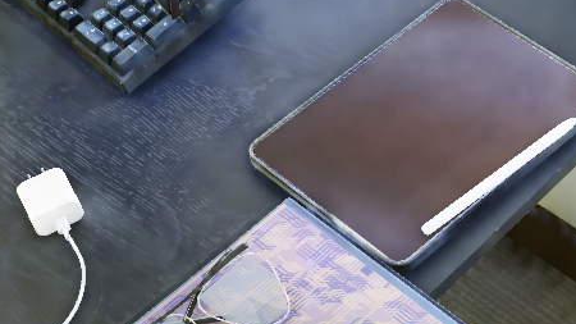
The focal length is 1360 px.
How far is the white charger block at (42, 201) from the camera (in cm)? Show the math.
Actual span ≈ 4.2 cm
Opposite edges: (25, 210), (71, 188)
Apparent span = √((71 - 25)² + (210 - 188)²) = 51 px
Depth = focal length × actual span / apparent span = 1360 × 4.2 / 51 = 112.0 cm
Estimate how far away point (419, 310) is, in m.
0.98
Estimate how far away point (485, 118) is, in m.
1.13
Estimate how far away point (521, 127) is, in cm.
112.1
